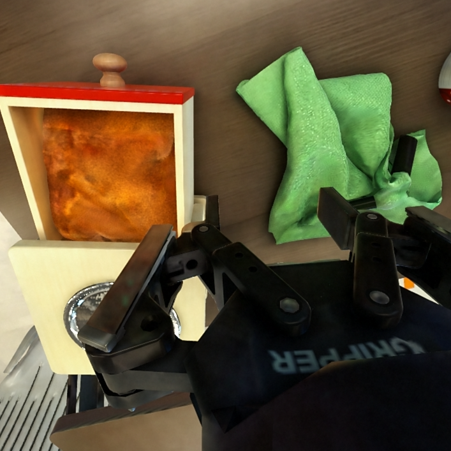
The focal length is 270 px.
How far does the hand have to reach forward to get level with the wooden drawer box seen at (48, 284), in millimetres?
10mm.
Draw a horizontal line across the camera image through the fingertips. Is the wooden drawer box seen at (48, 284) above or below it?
Below.
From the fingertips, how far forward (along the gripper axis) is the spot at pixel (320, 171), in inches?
3.6in.
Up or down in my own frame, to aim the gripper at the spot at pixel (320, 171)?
Down.
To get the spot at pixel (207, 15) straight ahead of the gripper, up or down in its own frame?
Up.
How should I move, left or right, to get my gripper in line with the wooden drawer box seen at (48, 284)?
Left.
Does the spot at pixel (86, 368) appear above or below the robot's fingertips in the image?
Below.
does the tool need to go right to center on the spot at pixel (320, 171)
Yes.
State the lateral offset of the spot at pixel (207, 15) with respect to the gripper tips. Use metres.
Left 0.037m.
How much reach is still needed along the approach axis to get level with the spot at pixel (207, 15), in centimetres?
12.0cm.
